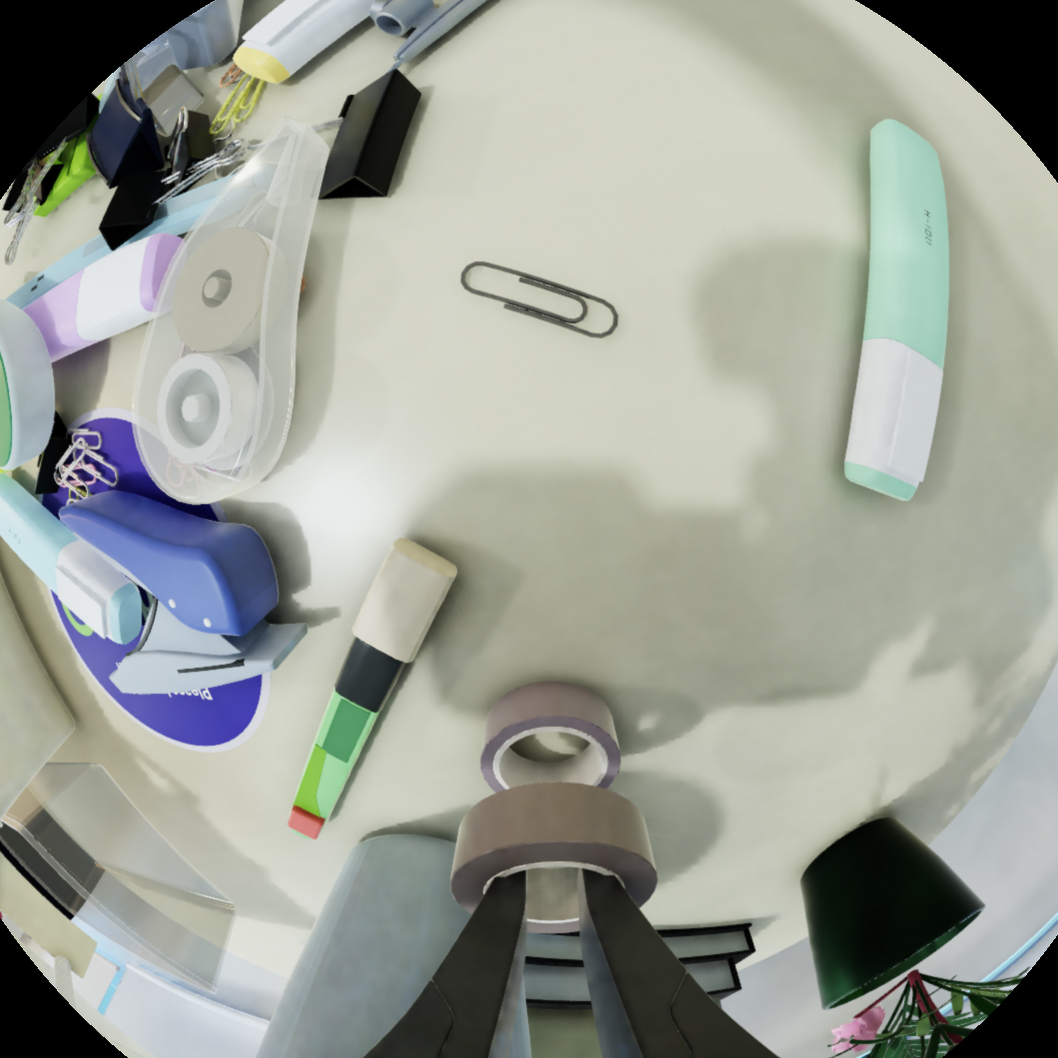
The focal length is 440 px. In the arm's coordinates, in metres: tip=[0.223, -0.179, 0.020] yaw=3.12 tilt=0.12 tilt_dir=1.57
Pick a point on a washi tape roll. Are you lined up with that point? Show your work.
Washi tape roll: at (572, 714)
Spot straight below the gripper: (549, 728)
Gap right in the image ≈ 0.005 m
Gap up in the image ≈ 0.017 m
Image right, in the arm's axes = (cos(yaw), sin(yaw)) = (cos(3.12), sin(3.12)) = (-1.000, 0.022)
Image up, in the arm's axes = (-sin(yaw), cos(yaw)) = (-0.022, -1.000)
Move = gap right · image right + gap up · image up = 0.005 · (-1.000, 0.022) + 0.017 · (-0.022, -1.000) = (-0.005, -0.017) m
Goal = tip + move = (0.223, -0.179) + (-0.005, -0.017) = (0.218, -0.196) m
Length of the move = √((-0.005)² + (-0.017)²) = 0.018 m
Lined up (within 0.02 m)? 0.018 < 0.02, so yes
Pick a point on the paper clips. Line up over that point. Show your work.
Paper clips: at (64, 471)
Spot straight below the gripper: (549, 728)
Gap right in the image ≈ -0.168 m
Gap up in the image ≈ 0.084 m
Image right, in the arm's axes = (cos(yaw), sin(yaw)) = (cos(3.12), sin(3.12)) = (-1.000, 0.022)
Image up, in the arm's axes = (-sin(yaw), cos(yaw)) = (-0.022, -1.000)
Move = gap right · image right + gap up · image up = -0.168 · (-1.000, 0.022) + 0.084 · (-0.022, -1.000) = (0.166, -0.088) m
Goal = tip + move = (0.223, -0.179) + (0.166, -0.088) = (0.389, -0.267) m
Length of the move = √(0.166² + (-0.088)²) = 0.188 m
Lined up to begin with (within 0.02 m)? 0.188 ≥ 0.02, so no
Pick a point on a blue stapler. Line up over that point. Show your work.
Blue stapler: at (233, 588)
Spot straight below the gripper: (549, 728)
Gap right in the image ≈ -0.072 m
Gap up in the image ≈ 0.052 m
Image right, in the arm's axes = (cos(yaw), sin(yaw)) = (cos(3.12), sin(3.12)) = (-1.000, 0.022)
Image up, in the arm's axes = (-sin(yaw), cos(yaw)) = (-0.022, -1.000)
Move = gap right · image right + gap up · image up = -0.072 · (-1.000, 0.022) + 0.052 · (-0.022, -1.000) = (0.071, -0.054) m
Goal = tip + move = (0.223, -0.179) + (0.071, -0.054) = (0.294, -0.233) m
Length of the move = √(0.071² + (-0.054)²) = 0.089 m
Lined up to begin with (within 0.02 m)? 0.089 ≥ 0.02, so no
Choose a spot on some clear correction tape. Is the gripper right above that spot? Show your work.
Clear correction tape: at (242, 407)
Spot straight below the gripper: (549, 728)
Gap right in the image ≈ -0.063 m
Gap up in the image ≈ 0.091 m
Image right, in the arm's axes = (cos(yaw), sin(yaw)) = (cos(3.12), sin(3.12)) = (-1.000, 0.022)
Image up, in the arm's axes = (-sin(yaw), cos(yaw)) = (-0.022, -1.000)
Move = gap right · image right + gap up · image up = -0.063 · (-1.000, 0.022) + 0.091 · (-0.022, -1.000) = (0.061, -0.092) m
Goal = tip + move = (0.223, -0.179) + (0.061, -0.092) = (0.284, -0.271) m
Length of the move = √(0.061² + (-0.092)²) = 0.110 m
Lined up (within 0.02 m)? 0.110 ≥ 0.02, so no
